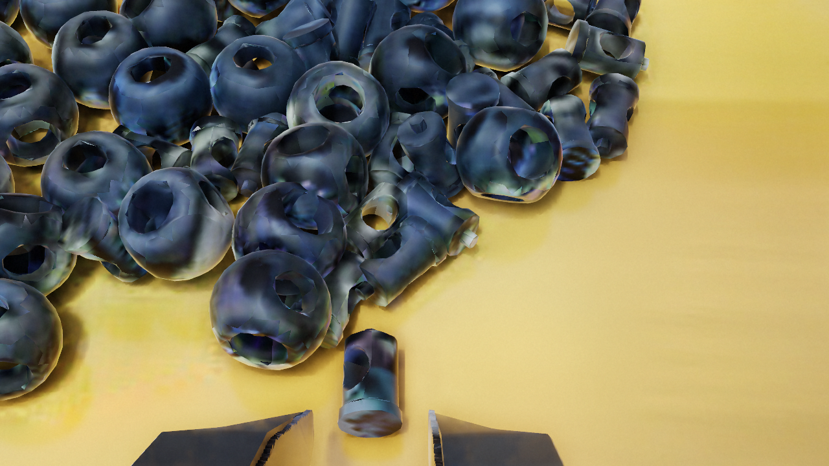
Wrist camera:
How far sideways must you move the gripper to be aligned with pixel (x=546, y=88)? Roughly 3.0 centimetres to the right for pixel (x=546, y=88).
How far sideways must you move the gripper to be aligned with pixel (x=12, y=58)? Roughly 6.7 centimetres to the left for pixel (x=12, y=58).
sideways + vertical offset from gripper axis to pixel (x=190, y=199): You'd move 2.8 centimetres to the left and 3.1 centimetres up.
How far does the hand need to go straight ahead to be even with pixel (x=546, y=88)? That'd be 4.7 centimetres.
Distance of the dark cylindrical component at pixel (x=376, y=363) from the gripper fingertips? Looks like 1.1 centimetres.
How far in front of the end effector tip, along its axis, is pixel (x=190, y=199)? Around 1.6 centimetres to go.
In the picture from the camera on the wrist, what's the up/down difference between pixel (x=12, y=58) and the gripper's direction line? A correction of 5.5 centimetres up.
